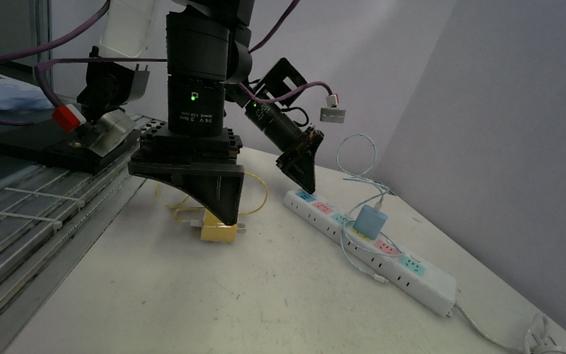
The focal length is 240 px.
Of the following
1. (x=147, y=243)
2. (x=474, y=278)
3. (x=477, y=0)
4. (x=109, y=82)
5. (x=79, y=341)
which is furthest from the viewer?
(x=477, y=0)

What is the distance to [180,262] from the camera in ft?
0.876

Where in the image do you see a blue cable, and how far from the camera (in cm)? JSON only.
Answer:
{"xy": [380, 279], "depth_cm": 34.5}

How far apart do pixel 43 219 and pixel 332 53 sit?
0.791m

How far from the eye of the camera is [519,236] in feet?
1.603

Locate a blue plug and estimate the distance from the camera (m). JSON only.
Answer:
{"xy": [369, 223], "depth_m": 0.389}

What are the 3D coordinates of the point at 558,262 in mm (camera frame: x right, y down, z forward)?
(501, 156, 429)

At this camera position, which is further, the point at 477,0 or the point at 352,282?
the point at 477,0

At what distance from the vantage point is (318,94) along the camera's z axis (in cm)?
80.5

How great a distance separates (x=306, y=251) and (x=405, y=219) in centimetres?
39.2

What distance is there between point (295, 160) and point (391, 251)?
0.223m

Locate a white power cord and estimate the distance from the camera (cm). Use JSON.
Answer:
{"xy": [550, 349], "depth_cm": 29.0}

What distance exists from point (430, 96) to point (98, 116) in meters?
0.904

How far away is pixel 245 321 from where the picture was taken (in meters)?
0.229

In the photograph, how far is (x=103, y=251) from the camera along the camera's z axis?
0.249 meters

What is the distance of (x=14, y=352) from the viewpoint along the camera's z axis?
0.158 meters

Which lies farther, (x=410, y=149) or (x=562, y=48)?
(x=410, y=149)

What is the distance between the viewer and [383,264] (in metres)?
0.358

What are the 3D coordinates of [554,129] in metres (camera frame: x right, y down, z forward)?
(0.546, -0.096, 0.475)

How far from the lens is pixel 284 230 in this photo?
0.393 meters
